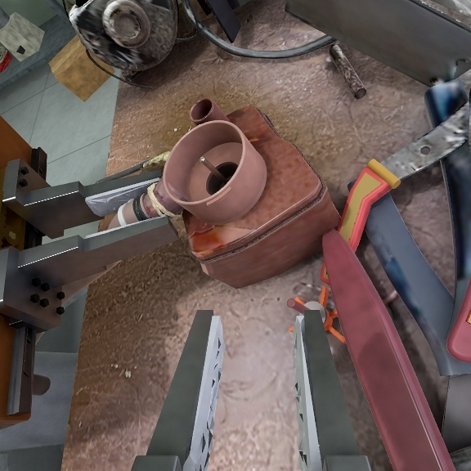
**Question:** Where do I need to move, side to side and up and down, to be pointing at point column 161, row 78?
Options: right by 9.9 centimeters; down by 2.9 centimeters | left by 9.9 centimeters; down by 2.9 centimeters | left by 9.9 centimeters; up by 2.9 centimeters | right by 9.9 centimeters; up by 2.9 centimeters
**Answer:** left by 9.9 centimeters; up by 2.9 centimeters

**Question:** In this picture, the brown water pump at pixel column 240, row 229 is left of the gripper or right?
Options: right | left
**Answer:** left

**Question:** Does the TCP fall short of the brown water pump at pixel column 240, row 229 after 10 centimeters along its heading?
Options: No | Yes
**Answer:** No

